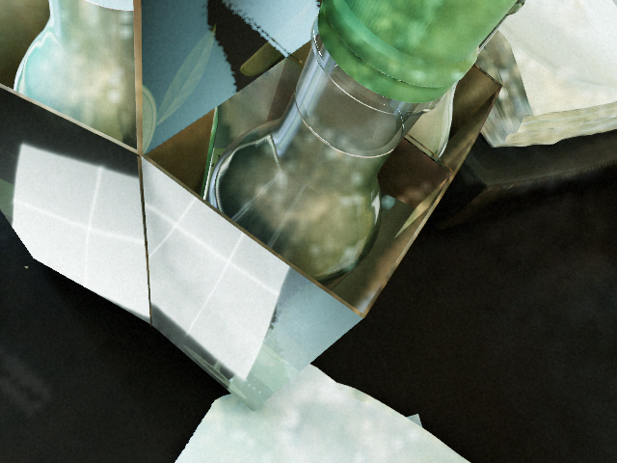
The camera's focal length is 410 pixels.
Q: I want the one farther from the camera, point (x=88, y=382) or point (x=403, y=161).
A: point (x=88, y=382)
Q: Does the camera see point (x=202, y=154) at a greater distance than point (x=450, y=319)? Answer yes or no.
A: No
Q: Where along the depth axis is point (x=560, y=189), counting from the camera, in centimeters? Just the number.
A: 29.5
Q: Checking: how far is point (x=202, y=154) from point (x=557, y=431), in centimeters? Just the number.
A: 23.2
Q: What's the camera's distance to point (x=294, y=358), in centimeters? Just the number.
A: 11.0
Q: depth of point (x=557, y=431)
Answer in centimeters. Just the number.
A: 21.6
